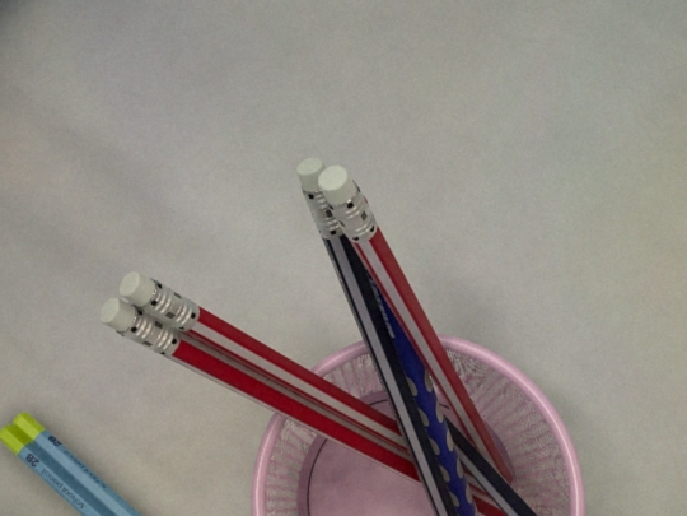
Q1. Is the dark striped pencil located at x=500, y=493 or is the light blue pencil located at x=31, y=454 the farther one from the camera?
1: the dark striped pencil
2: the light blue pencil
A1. 2

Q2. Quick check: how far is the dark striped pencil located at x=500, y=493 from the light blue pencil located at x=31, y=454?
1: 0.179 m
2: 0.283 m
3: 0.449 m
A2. 1

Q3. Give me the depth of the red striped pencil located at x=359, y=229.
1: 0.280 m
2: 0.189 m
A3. 2

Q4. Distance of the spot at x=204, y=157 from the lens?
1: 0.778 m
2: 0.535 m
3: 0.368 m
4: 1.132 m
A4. 3

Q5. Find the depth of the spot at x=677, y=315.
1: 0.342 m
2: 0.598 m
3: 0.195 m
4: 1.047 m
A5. 1

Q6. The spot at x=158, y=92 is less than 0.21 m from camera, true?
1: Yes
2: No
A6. 2

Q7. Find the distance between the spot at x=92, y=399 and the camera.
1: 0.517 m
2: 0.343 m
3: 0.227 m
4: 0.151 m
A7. 2

